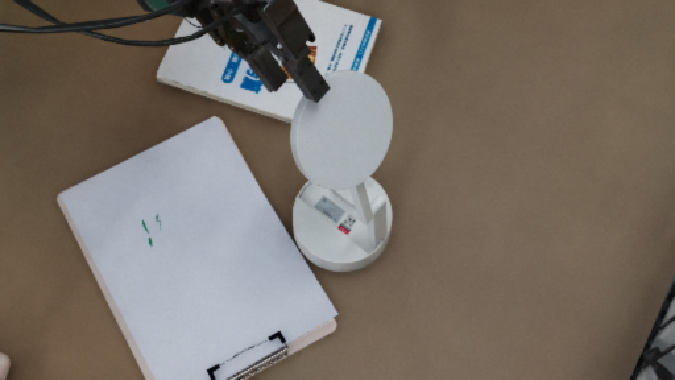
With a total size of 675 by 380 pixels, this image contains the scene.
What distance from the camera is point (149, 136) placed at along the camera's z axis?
134.6 centimetres

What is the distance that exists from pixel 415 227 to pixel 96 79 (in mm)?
440

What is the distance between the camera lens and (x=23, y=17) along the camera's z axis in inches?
55.17

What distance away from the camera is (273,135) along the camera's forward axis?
1.35 metres

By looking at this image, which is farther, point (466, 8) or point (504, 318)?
point (466, 8)

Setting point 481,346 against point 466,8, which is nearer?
point 481,346

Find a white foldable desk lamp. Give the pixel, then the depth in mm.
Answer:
(346, 226), 1282 mm

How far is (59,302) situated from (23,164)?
18.3cm

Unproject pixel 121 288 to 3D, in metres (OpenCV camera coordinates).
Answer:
(-0.251, 0.114, 1.273)

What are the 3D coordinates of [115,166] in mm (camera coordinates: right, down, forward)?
(-269, -28, 1326)

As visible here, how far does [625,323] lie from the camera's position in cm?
127.0

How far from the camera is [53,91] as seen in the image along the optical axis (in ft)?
4.48

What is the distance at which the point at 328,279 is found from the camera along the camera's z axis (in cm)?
128.5

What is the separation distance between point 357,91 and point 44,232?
465 mm

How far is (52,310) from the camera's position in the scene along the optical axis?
1268 mm

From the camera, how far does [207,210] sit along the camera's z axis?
130.8 cm

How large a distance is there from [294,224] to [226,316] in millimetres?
131
